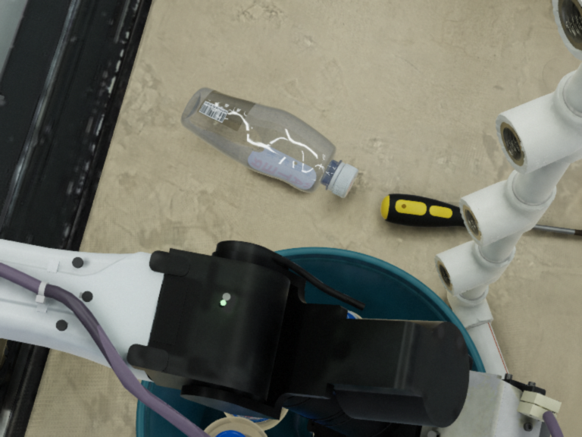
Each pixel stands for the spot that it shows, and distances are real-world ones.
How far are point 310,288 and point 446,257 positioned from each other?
0.123m

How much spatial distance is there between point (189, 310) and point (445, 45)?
2.126 feet

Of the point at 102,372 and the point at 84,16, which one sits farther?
the point at 84,16

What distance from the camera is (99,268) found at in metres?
0.577

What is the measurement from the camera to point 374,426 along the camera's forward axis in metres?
0.676

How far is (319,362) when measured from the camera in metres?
0.590

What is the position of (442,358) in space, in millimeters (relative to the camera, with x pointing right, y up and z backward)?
(82, -75, -590)

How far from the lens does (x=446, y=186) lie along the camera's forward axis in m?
1.094

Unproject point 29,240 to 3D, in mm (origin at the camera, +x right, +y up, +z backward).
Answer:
(-254, -22, -1067)

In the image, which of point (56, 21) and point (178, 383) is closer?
point (178, 383)

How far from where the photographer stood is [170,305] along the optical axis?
569mm

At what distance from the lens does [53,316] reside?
22.45 inches

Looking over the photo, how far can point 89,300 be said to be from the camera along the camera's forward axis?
0.570m

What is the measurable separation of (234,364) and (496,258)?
37.6 cm

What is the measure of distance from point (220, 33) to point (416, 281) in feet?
1.494

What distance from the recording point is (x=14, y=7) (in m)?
1.134

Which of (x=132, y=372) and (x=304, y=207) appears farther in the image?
(x=304, y=207)

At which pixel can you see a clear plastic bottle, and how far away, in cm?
[301, 147], 104.4 cm
